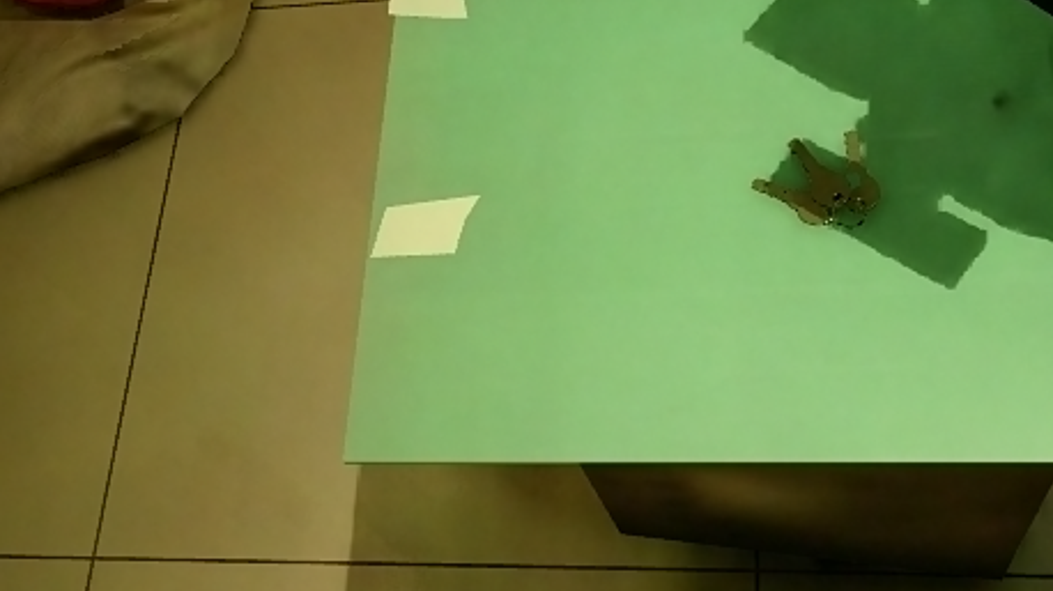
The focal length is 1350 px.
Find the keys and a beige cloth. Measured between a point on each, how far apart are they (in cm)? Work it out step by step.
Keys: pixel (812, 203), depth ≈ 64.1 cm
Beige cloth: pixel (111, 67), depth ≈ 144.2 cm
Offset across the image ≈ 61.3 cm
Depth offset = 144.2 − 64.1 = 80.1 cm
Total distance = √(offset across the image² + depth offset²) = √(61.3² + 80.1²) = 100.9 cm
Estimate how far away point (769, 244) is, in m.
0.639
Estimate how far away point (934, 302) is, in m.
0.610
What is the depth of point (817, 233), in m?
0.636
